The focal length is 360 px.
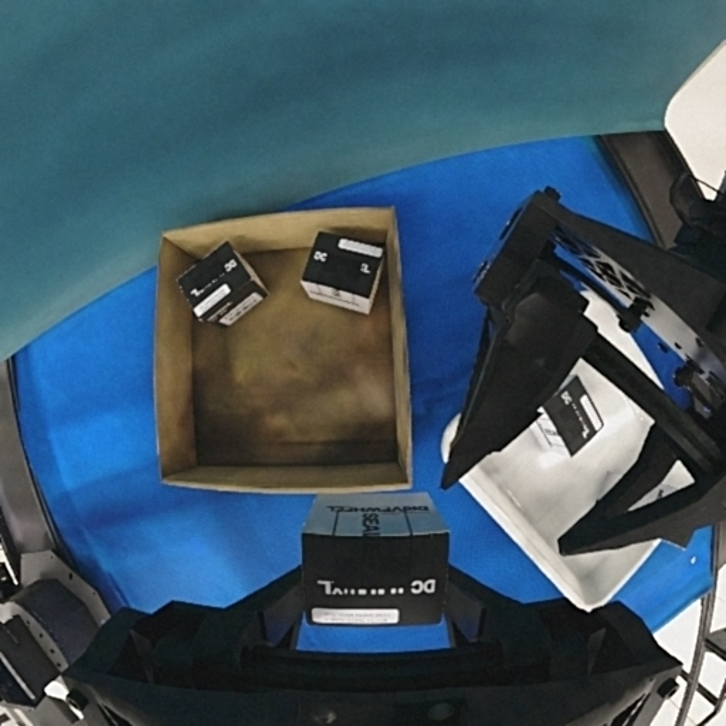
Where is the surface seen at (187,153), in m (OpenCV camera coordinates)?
(-0.148, -0.177, 0.244)

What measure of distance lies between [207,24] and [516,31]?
247 mm

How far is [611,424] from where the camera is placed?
12.84 inches

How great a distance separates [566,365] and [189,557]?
402 mm

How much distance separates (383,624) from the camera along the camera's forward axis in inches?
4.87

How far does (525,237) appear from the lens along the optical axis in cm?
9.0

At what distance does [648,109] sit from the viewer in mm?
309

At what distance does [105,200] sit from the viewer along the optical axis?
243 mm

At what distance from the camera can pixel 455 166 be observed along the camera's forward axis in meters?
0.35

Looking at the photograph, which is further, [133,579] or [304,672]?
[133,579]

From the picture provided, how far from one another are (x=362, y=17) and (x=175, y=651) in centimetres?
33.2

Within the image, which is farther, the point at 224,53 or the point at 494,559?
the point at 494,559

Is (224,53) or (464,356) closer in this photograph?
(224,53)

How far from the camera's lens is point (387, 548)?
0.413 feet

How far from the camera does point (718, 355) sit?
2.65 inches

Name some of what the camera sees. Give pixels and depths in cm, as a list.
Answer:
- black box (348,271): 28.2 cm

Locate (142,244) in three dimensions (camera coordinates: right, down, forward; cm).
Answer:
(-22.8, -12.2, 31.1)

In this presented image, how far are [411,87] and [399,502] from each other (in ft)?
1.07
